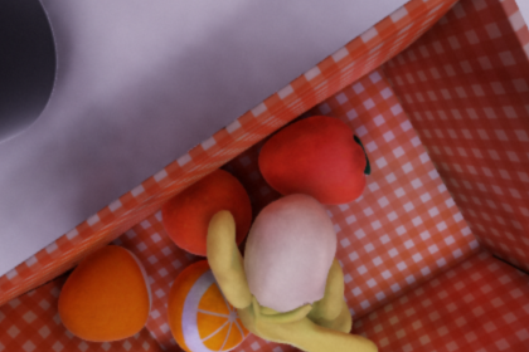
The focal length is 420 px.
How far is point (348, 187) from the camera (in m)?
0.192
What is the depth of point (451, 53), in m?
0.163
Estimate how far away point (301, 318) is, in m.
0.200
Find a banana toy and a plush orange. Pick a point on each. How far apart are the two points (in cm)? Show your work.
Banana toy: at (290, 239), depth ≈ 17.4 cm
Plush orange: at (120, 303), depth ≈ 21.3 cm
Offset in the image plane ≈ 9.2 cm
Depth offset = 21.3 − 17.4 = 3.9 cm
Distance = √(offset in the image plane² + depth offset²) = √(9.2² + 3.9²) = 10.0 cm
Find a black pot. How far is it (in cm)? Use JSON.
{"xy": [11, 29], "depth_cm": 17.9}
